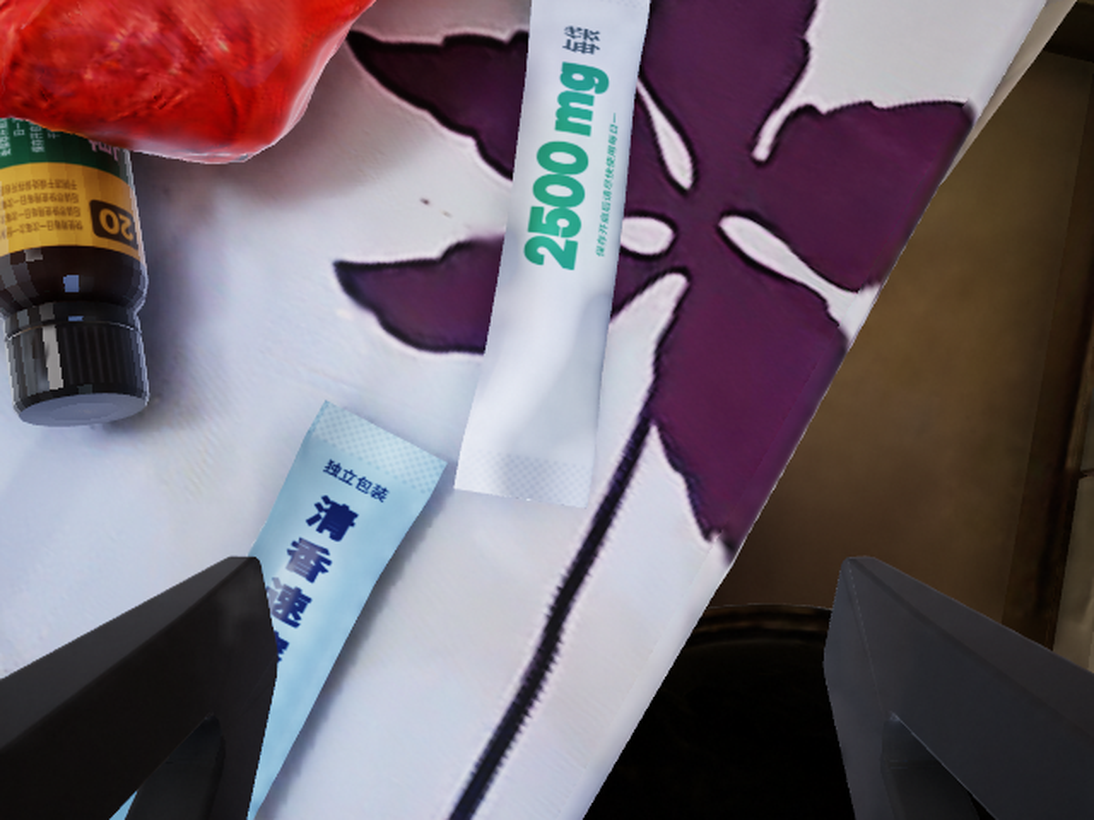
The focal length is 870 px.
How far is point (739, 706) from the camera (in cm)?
49.0
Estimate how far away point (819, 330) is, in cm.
15.9
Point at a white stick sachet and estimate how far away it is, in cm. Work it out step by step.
Location: (525, 351)
Edges: (504, 237), (618, 254)
Size in pixels = sqrt((618 - 504)^2 + (254 - 237)^2) = 115 px
True size ≈ 2.1 cm
Distance = focal length * true size / size in pixels = 870 * 2.1 / 115 = 15.9 cm
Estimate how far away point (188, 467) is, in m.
0.154
